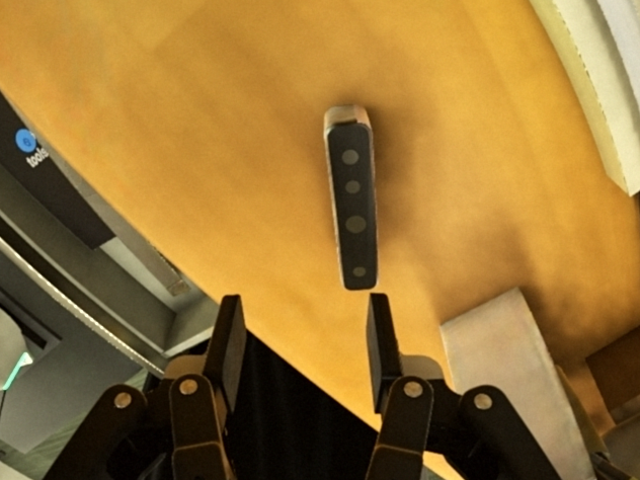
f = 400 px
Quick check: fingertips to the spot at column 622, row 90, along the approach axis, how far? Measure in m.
0.030
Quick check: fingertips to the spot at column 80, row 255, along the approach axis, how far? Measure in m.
0.199
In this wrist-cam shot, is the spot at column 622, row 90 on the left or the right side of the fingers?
right
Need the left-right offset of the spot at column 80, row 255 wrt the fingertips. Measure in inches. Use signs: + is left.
9.8
